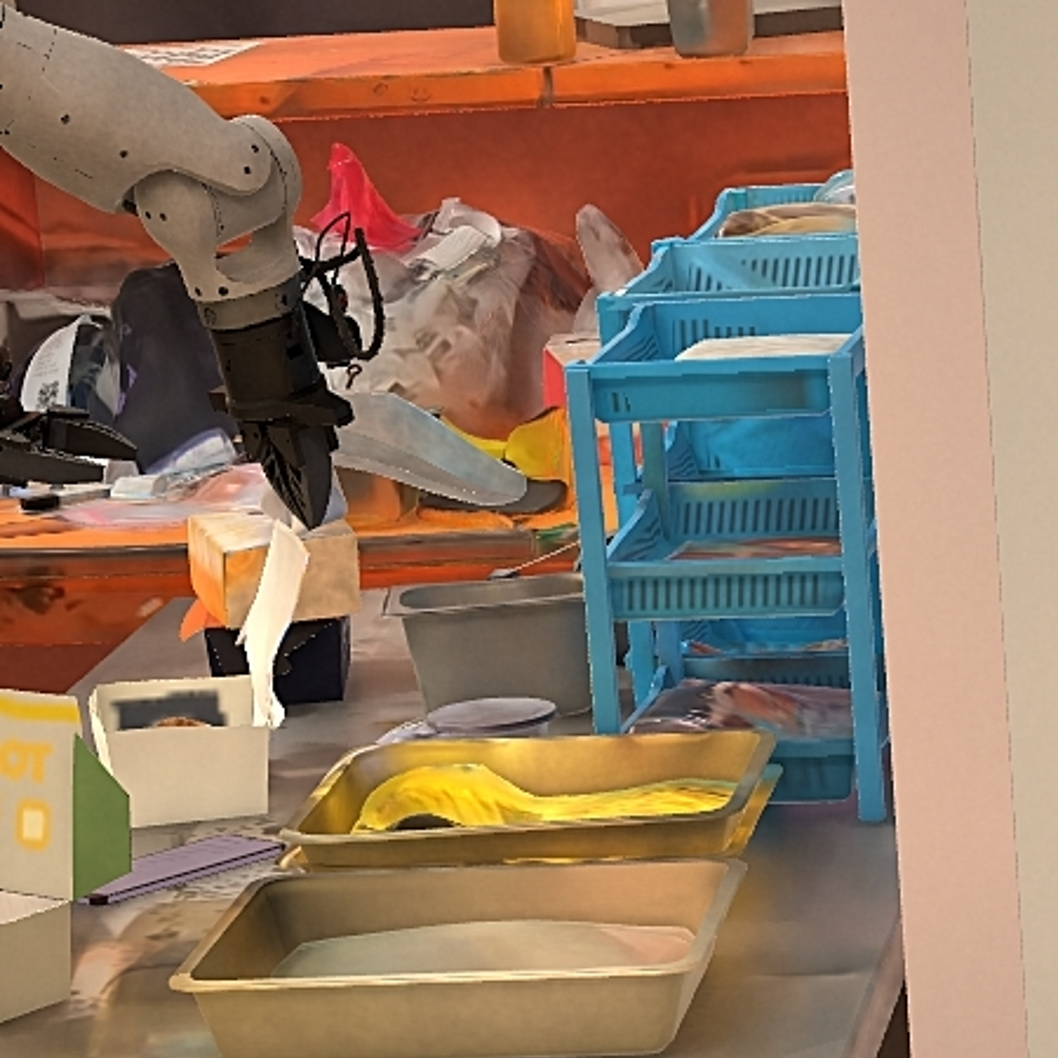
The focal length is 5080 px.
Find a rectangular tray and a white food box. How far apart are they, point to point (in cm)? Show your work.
Rectangular tray: at (744, 748), depth ≈ 348.6 cm
White food box: at (151, 777), depth ≈ 363.1 cm
Offset in the image plane ≈ 42.9 cm
Depth offset = 363.1 - 348.6 = 14.5 cm
Total distance = √(offset in the image plane² + depth offset²) = √(42.9² + 14.5²) = 45.3 cm
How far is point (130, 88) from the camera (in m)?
3.50
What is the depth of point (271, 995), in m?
3.00
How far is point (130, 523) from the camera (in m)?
4.83
